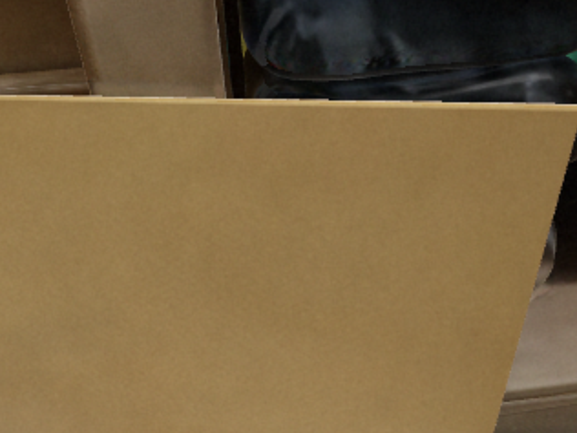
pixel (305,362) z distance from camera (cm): 12
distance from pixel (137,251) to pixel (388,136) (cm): 6
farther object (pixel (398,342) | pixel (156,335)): pixel (156,335)
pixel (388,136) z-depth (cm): 10
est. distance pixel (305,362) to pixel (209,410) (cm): 3
